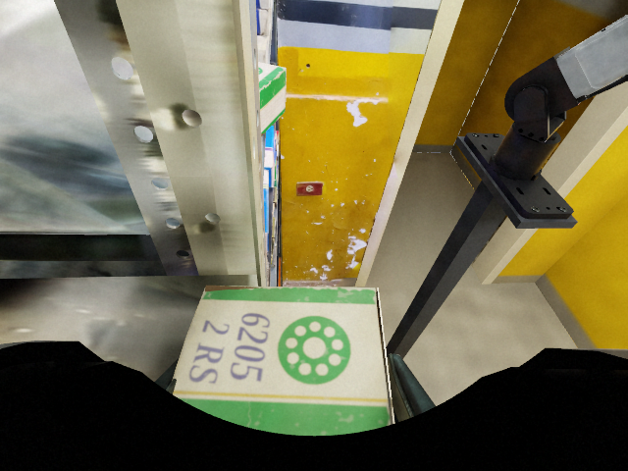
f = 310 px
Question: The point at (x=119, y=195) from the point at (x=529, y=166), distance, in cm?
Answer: 48.3

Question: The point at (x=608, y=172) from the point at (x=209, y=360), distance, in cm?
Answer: 201.2

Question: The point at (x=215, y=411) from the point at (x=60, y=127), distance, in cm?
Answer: 27.1

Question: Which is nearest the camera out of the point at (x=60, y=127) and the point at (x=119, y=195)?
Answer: point at (x=119, y=195)

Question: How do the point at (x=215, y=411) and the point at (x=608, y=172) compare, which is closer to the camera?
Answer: point at (x=215, y=411)

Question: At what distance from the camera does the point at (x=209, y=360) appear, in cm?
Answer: 10.2

